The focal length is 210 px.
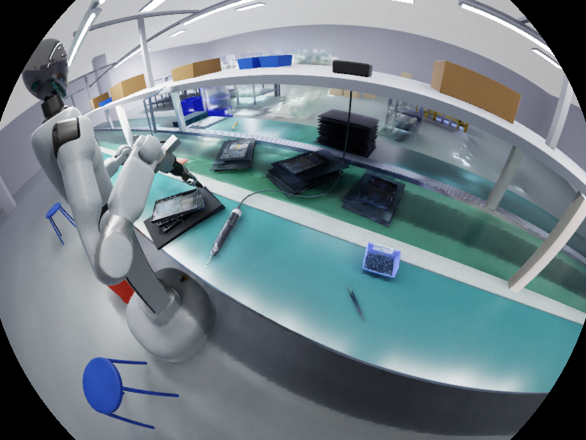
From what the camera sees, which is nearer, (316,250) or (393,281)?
(393,281)

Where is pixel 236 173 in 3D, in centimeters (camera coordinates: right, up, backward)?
(-30.1, 24.8, -109.9)

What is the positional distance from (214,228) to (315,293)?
0.450m

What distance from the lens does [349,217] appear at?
33.02 inches

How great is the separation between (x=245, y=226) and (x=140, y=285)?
1.913ft

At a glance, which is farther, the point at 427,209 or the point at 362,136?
the point at 362,136

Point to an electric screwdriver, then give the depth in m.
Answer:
[236,214], 0.778 m

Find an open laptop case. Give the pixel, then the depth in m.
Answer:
[181,207], 0.780 m

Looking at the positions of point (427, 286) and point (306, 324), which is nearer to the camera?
point (306, 324)

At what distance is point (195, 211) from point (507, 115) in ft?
4.088

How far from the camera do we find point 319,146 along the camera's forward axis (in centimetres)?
126.3

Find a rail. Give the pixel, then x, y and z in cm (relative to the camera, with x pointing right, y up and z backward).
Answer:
[290, 212], at (-1.0, 2.8, -82.1)

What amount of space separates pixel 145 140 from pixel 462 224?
1293 mm

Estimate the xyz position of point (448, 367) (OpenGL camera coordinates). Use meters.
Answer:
(0.425, -0.402, -0.373)

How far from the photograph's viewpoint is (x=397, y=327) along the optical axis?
0.487 m

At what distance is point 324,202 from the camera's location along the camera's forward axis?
90.6 cm

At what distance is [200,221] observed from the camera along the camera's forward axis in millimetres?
789

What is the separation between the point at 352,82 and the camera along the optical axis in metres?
0.438

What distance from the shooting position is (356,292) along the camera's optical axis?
576 millimetres

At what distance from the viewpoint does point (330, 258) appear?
0.669 meters
